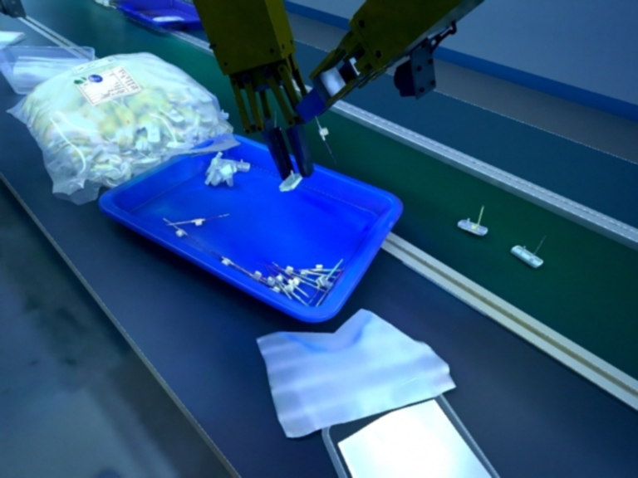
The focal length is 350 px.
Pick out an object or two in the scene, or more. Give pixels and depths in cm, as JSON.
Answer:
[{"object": "blue tray", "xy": [289, 225], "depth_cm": 49.2}, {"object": "clear plastic tray", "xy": [341, 465], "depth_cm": 27.9}, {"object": "white sheet", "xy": [372, 362], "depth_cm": 35.2}]

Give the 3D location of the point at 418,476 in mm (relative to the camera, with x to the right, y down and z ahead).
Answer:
(78, 187, 276)

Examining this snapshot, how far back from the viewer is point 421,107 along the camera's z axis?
0.90m

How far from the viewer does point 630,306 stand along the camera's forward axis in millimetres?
473

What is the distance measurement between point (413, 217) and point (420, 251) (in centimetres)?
9.4

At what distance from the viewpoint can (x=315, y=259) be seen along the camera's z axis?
448mm

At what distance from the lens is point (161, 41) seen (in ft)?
3.69

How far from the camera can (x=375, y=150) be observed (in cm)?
72.6

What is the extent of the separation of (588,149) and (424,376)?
2.572 ft

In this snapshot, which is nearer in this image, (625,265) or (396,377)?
(396,377)

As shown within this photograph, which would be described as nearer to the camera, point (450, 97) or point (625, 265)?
point (625, 265)

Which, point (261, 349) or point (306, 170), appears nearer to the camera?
point (261, 349)

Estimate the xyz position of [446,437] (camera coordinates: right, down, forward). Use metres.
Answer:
(0.110, 0.172, 0.303)

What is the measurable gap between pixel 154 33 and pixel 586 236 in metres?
1.35

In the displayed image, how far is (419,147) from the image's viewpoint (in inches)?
29.19

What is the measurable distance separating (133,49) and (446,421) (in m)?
1.22

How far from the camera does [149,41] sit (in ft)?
3.64

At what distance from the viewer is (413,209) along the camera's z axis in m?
0.58
